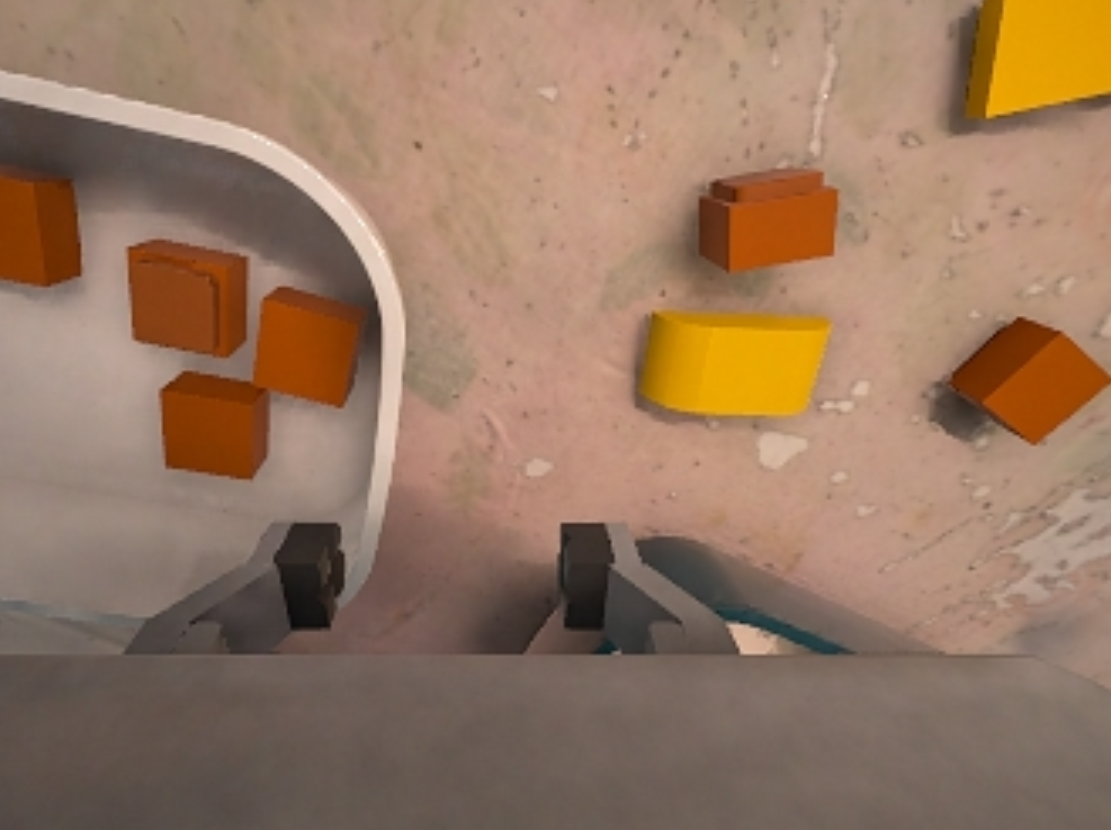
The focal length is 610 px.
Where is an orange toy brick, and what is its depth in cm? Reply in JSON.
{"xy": [194, 281], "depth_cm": 19.3}
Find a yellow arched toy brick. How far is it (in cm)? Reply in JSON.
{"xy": [680, 359], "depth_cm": 21.2}
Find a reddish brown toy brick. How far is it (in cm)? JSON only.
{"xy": [747, 224], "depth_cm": 18.1}
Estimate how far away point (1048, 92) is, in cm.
18.1
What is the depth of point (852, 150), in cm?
20.0
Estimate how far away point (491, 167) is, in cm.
20.2
